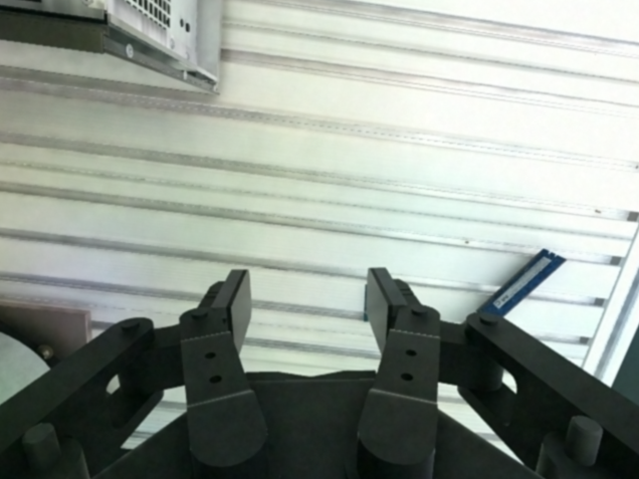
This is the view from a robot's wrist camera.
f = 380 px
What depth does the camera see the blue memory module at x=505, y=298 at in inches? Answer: 12.7
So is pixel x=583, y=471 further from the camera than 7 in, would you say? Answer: No
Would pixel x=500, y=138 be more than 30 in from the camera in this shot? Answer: No
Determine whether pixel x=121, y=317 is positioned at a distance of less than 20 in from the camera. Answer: Yes
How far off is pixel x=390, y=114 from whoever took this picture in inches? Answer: 11.6
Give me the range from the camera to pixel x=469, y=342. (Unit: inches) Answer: 4.2
